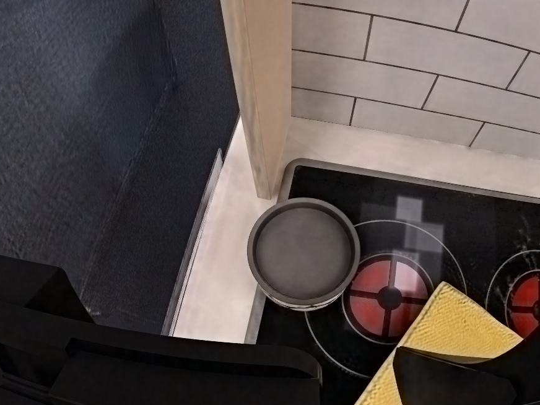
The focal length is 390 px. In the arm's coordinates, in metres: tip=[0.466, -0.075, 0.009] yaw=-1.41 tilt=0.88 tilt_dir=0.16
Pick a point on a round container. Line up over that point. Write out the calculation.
Round container: at (282, 257)
Going straight down, the gripper lands at: (304, 358)
Error right in the image ≈ -0.014 m
Error up in the image ≈ 0.057 m
Image right, in the arm's axes = (cos(yaw), sin(yaw)) = (cos(-1.41), sin(-1.41)) = (0.160, -0.987)
Image up, in the arm's axes = (-sin(yaw), cos(yaw)) = (0.987, 0.160)
Move = error right × image right + error up × image up = -0.014 × (0.160, -0.987) + 0.057 × (0.987, 0.160) = (0.054, 0.023) m
New position = tip + move = (0.466, -0.075) + (0.054, 0.023) = (0.520, -0.052) m
Distance to move = √(0.054² + 0.023²) = 0.059 m
Lined up before moving (within 0.02 m)? 0.059 ≥ 0.02, so no
